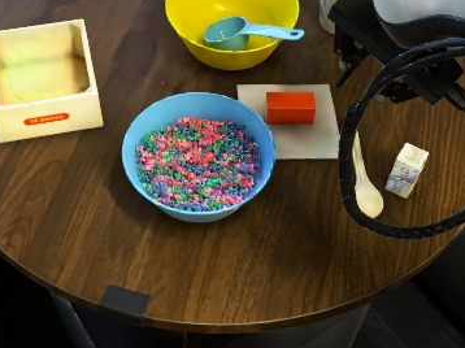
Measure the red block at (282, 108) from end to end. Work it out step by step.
Actual size ~ 6.2 cm
Edge pixels: (265, 108), (315, 108)
Apparent size = 315 - 265 = 50 px
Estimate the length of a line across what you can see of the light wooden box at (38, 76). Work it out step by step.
Actual size ~ 14.5 cm
Edge pixels: (30, 26), (48, 134)
Apparent size = sqrt((48 - 30)**2 + (134 - 26)**2) = 109 px
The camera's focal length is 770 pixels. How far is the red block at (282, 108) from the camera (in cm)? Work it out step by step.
Depth = focal length * actual size / apparent size = 770 * 6.2 / 50 = 95.5 cm
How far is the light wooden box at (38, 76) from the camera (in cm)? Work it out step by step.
Depth = focal length * actual size / apparent size = 770 * 14.5 / 109 = 102.4 cm
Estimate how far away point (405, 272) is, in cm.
88.2
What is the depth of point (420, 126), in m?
0.997
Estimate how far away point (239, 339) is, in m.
1.326
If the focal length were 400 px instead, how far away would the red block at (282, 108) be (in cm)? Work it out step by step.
Depth = focal length * actual size / apparent size = 400 * 6.2 / 50 = 49.6 cm
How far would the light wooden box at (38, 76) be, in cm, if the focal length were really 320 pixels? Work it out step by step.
Depth = focal length * actual size / apparent size = 320 * 14.5 / 109 = 42.6 cm
